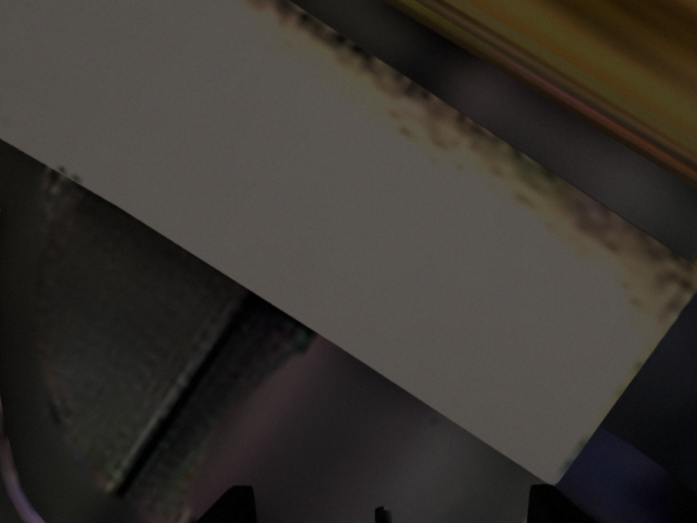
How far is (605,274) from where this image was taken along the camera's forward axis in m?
0.142

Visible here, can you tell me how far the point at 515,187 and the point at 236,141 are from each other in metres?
0.053

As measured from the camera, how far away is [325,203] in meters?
0.142

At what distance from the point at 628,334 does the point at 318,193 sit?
64mm

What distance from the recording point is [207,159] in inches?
5.58

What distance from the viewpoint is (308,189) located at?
0.142 metres

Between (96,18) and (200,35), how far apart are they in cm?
2.0

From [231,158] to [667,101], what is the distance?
0.079m

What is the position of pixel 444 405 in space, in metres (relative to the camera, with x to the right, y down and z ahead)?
(0.018, 0.028, 0.144)

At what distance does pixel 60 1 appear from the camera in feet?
0.461

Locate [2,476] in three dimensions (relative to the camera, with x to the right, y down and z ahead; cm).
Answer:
(-8.0, 5.0, 17.6)

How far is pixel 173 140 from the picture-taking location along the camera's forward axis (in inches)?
5.58

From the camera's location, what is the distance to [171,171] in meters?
0.142

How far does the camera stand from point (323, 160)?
0.464ft
